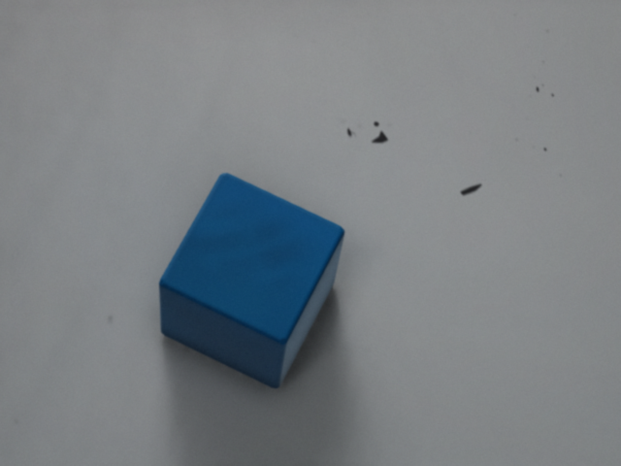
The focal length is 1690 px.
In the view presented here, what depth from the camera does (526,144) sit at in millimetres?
665

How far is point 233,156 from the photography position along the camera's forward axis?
0.654 meters

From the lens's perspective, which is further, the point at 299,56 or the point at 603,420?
the point at 299,56

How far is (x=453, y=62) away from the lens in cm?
67.8

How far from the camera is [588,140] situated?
66.8 centimetres

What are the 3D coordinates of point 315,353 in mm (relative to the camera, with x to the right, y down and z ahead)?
(2, 44, 623)

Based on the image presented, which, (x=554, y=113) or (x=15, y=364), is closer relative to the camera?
(x=15, y=364)

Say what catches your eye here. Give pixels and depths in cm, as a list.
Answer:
- blue cube (248, 294): 57.7 cm

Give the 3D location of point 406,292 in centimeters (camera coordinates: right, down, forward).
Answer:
(3.6, 2.2, 63.5)

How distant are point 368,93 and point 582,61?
8.9 centimetres

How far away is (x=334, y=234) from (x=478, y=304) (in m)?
0.077

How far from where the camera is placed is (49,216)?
2.094 ft

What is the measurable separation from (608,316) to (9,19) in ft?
0.858

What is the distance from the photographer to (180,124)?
0.658 m

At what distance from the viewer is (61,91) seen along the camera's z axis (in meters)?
0.660

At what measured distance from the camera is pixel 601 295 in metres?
0.640

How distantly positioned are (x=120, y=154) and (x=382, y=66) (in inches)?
4.36

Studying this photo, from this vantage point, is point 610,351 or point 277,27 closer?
point 610,351
